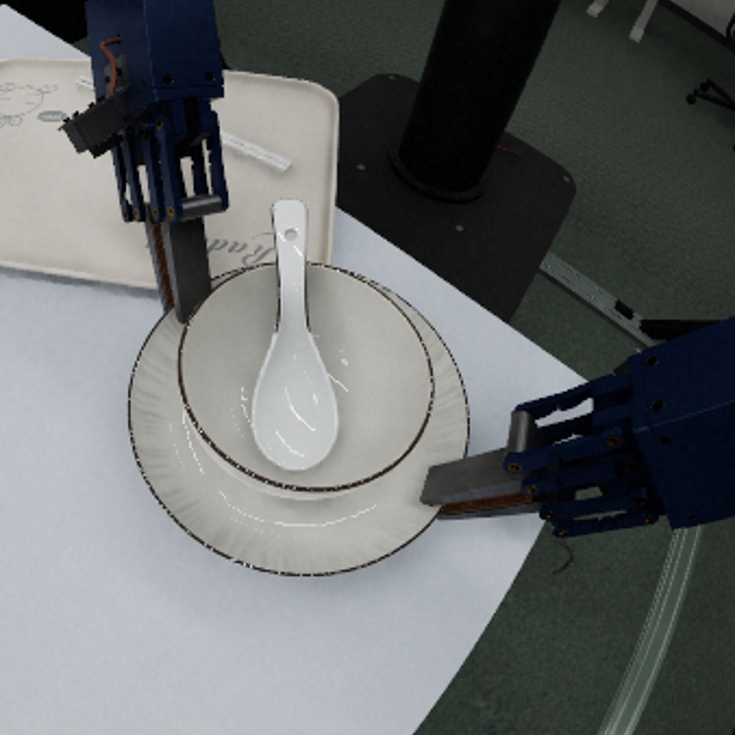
> What depth does the camera see the white ceramic spoon at pixel (307,435) at? Measure in mm.
271 mm
> Which lies at the greater depth: the spot at pixel (299,466) or the spot at pixel (64,66)?
the spot at pixel (64,66)
> I'd like the distance from the camera to the spot at pixel (594,253). Measure in mm.
1458 mm
> The spot at pixel (683,433) is how far from the camera? Measure in mm.
172 mm
> Which of the spot at pixel (655,551) and the spot at pixel (238,157) is at the front, depth-wise?
the spot at pixel (238,157)
> Tell me the distance between the camera and the spot at pixel (238,283). Measure in mm.
251 mm
